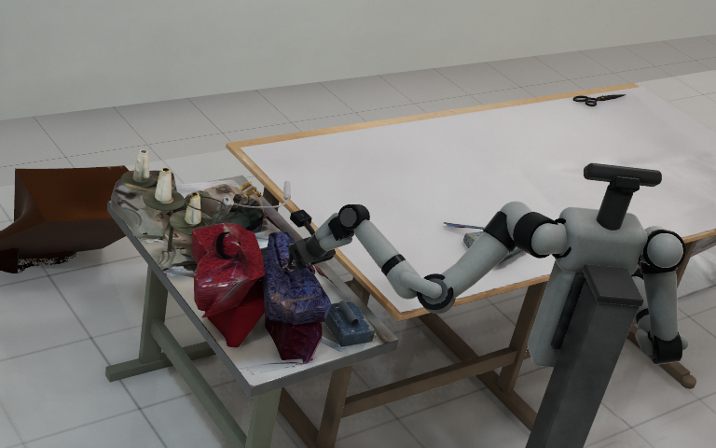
Would the surface at (x=662, y=286) be more than 400 centimeters from the camera in this shot? Answer yes or no.
=> no
How much distance lies between the surface at (x=662, y=286) and the surface at (x=226, y=287), point to point? Round it.
=> about 108 centimeters
Tell me the distance between the surface at (x=693, y=415) and the surface at (x=350, y=436). Round it.
=> about 135 centimeters
Need depth of the surface at (x=170, y=411) from the camera. Round it.
=> about 370 centimeters
Is the surface at (x=290, y=424) nearer than 160 centimeters to the camera or not? Answer yes or no.
=> no
